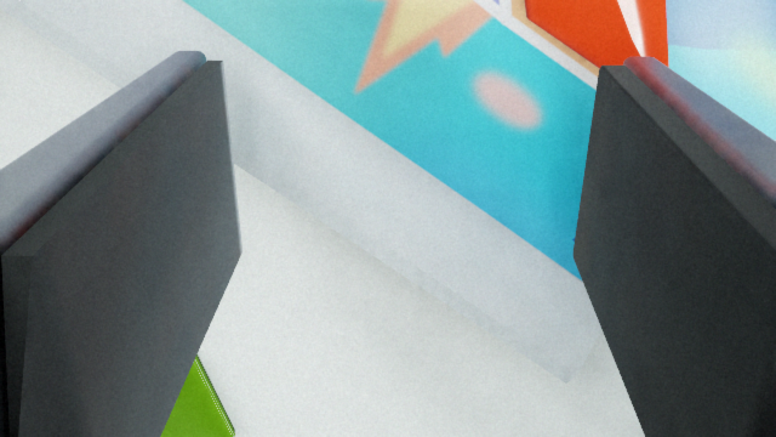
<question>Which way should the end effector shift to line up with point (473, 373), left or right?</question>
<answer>right</answer>
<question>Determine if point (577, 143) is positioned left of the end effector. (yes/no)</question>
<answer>no</answer>
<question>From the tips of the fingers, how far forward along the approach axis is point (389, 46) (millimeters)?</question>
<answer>around 25 mm</answer>
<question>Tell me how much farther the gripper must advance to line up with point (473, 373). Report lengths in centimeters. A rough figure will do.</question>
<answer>around 5 cm</answer>
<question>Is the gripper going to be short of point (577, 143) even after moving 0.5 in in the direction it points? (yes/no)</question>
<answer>yes</answer>
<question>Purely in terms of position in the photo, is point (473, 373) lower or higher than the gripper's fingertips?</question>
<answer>lower</answer>
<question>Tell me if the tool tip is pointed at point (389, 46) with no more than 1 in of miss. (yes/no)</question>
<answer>yes</answer>
